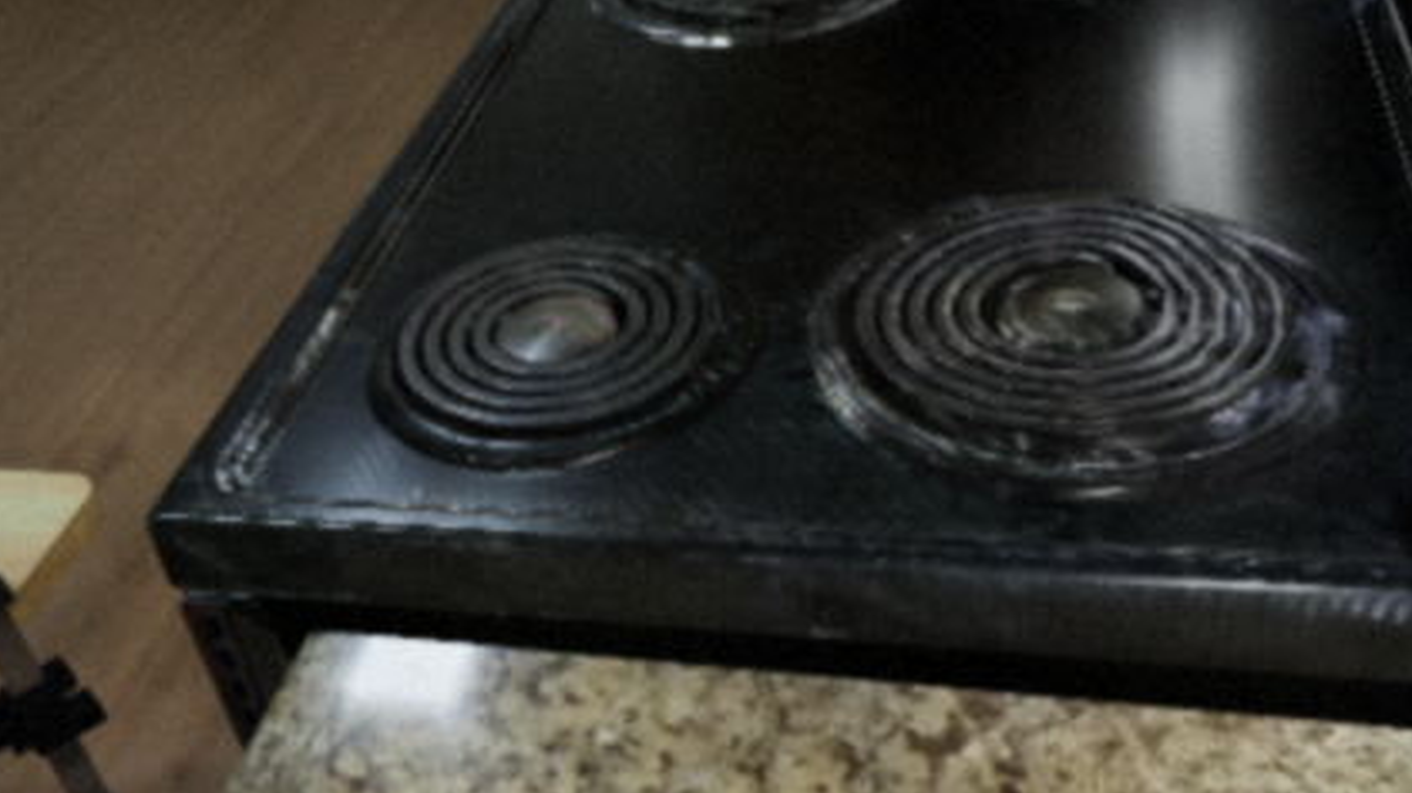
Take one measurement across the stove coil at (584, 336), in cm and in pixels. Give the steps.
Physical span: about 14.9 cm
Endpoints: (400, 336), (711, 336)
Apparent span = 711 - 400 = 311 px
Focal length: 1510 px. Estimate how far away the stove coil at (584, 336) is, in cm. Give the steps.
Distance from the camera = focal length * physical span / apparent span = 1510 * 14.9 / 311 = 72.3 cm
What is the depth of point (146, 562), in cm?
204.7
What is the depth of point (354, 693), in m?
0.624
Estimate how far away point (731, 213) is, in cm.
79.6
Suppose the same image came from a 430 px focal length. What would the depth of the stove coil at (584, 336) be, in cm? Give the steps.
Distance from the camera = focal length * physical span / apparent span = 430 * 14.9 / 311 = 20.6 cm
